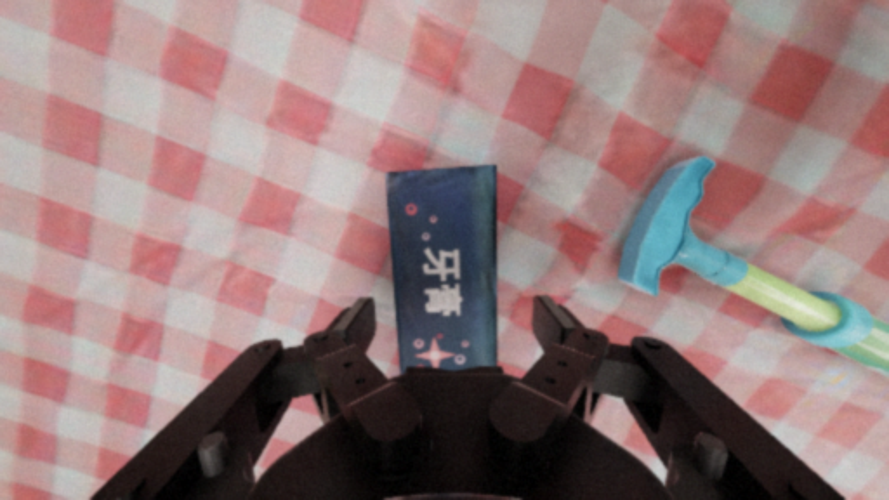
lateral correction for pixel (610, 172): right
gripper tip distance to pixel (504, 70) (centimeters): 13.2
pixel (610, 172) up/down from approach axis (gripper frame) (centimeters; positive means down): -7.4
pixel (719, 313) left-right relation to gripper: right
gripper-frame vertical shift to pixel (719, 313) (centimeters; count down as positive): +1.2
